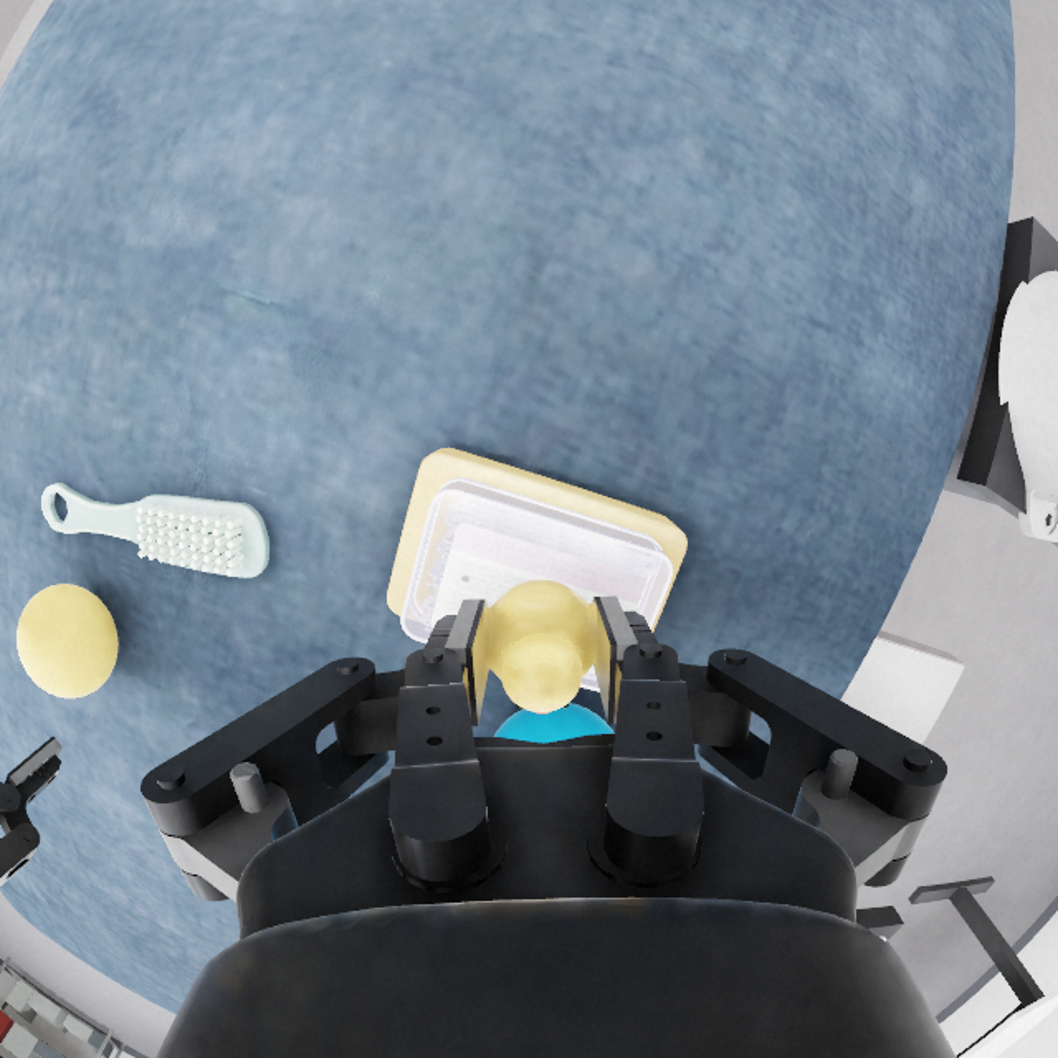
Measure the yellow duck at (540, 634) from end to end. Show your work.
Actual span ≈ 3.6 cm
Edge pixels: (540, 578), (540, 713)
Span in the image = 713 - 578 = 135 px
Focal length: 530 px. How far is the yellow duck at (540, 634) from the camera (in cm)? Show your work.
Depth = focal length × actual span / span in the image = 530 × 3.6 / 135 = 14.1 cm
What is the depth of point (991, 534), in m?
0.996
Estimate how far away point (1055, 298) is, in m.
0.160
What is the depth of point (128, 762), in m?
0.273
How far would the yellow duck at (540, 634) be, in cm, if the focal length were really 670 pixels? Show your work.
Depth = focal length × actual span / span in the image = 670 × 3.6 / 135 = 17.9 cm
